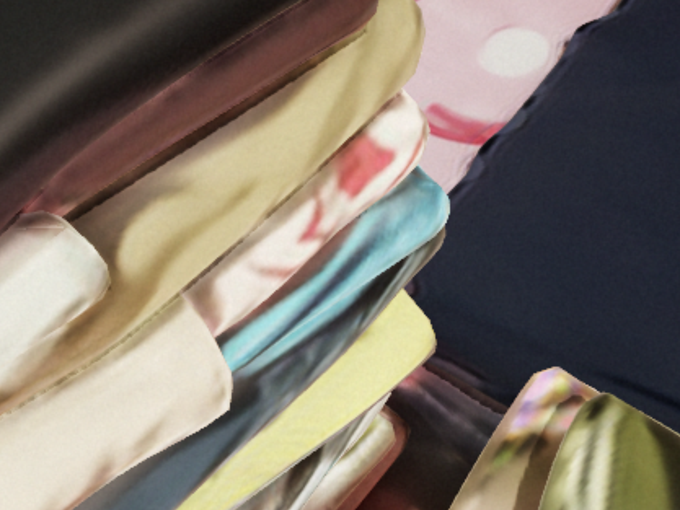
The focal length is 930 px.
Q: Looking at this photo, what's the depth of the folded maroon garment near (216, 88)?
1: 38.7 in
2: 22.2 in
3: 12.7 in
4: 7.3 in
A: 4
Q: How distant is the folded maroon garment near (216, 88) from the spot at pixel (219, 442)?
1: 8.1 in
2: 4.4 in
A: 2
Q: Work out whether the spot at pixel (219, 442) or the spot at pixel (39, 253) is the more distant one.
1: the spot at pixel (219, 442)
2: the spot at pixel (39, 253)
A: 1
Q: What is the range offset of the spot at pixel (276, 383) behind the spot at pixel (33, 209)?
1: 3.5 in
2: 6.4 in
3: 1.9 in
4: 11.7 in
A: 1
